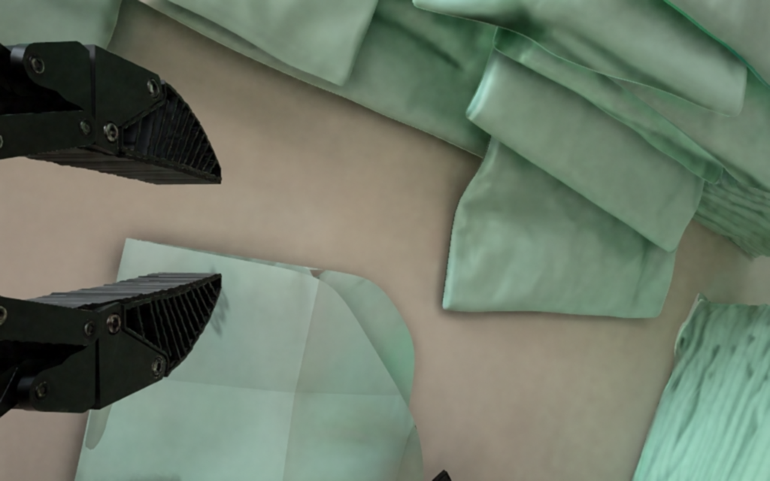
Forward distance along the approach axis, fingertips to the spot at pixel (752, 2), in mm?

159 millimetres

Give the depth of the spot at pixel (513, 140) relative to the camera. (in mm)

333 millimetres

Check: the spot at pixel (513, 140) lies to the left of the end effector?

no

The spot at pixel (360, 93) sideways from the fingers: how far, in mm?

right by 45 millimetres

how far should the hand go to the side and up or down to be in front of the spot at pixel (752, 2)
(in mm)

right by 291 millimetres / up by 143 millimetres

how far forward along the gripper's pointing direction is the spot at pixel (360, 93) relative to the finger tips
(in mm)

138 millimetres

